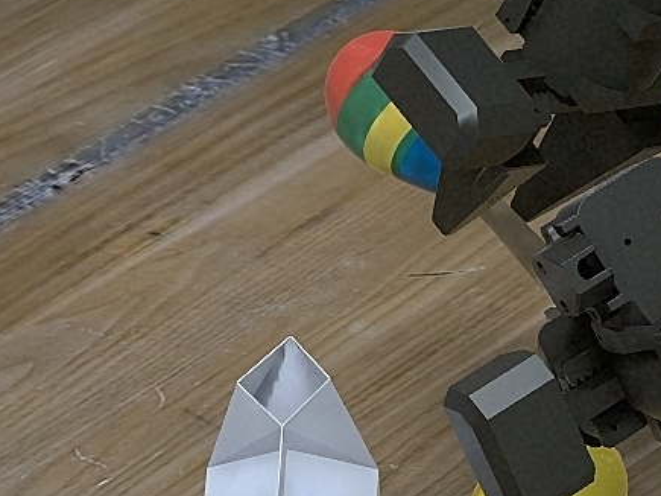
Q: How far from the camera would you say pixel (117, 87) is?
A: Relative to the camera, pixel (117, 87) sits at a depth of 2.44m.
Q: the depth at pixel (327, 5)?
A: Pixel (327, 5) has a depth from the camera of 2.51m.
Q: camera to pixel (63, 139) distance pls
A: From the viewpoint of this photo, pixel (63, 139) is 2.40m away.
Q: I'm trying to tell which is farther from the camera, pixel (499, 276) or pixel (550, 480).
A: Between pixel (499, 276) and pixel (550, 480), the one lying at greater depth is pixel (499, 276).
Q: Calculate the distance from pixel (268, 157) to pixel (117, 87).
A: Going straight from pixel (268, 157) to pixel (117, 87) covers 0.10m.
